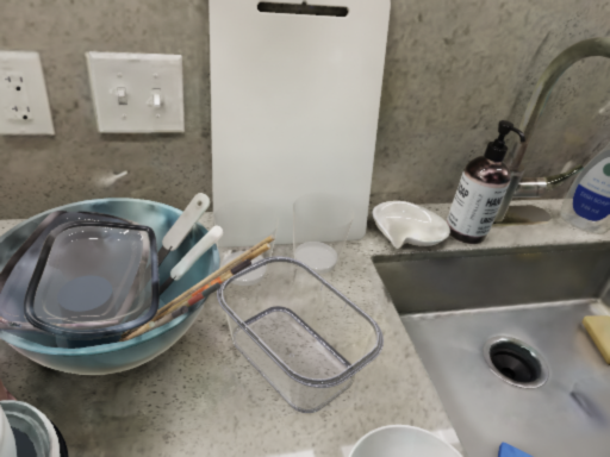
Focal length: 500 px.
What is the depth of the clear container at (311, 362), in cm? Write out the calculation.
Actual size ≈ 13.7 cm
Edge pixels: (252, 365), (335, 288)
Apparent size = √((335 − 252)² + (365 − 288)²) = 113 px
Depth = focal length × actual size ÷ apparent size = 500 × 13.7 ÷ 113 = 60.6 cm
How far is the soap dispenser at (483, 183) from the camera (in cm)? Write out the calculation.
Actual size ≈ 21.4 cm
Edge pixels: (459, 241), (509, 121)
Apparent size = √((509 − 459)² + (241 − 121)²) = 130 px
Depth = focal length × actual size ÷ apparent size = 500 × 21.4 ÷ 130 = 82.3 cm
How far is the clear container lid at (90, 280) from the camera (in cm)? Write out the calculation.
Actual size ≈ 12.9 cm
Edge pixels: (30, 280), (158, 280)
Apparent size = 158 − 30 = 128 px
Depth = focal length × actual size ÷ apparent size = 500 × 12.9 ÷ 128 = 50.4 cm
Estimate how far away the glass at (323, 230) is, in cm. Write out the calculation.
Actual size ≈ 12.3 cm
Edge pixels: (323, 192), (323, 273)
Apparent size = 273 − 192 = 81 px
Depth = focal length × actual size ÷ apparent size = 500 × 12.3 ÷ 81 = 75.9 cm
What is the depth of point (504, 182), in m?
0.80
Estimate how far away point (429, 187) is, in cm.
93.4
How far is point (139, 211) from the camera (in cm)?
67.8
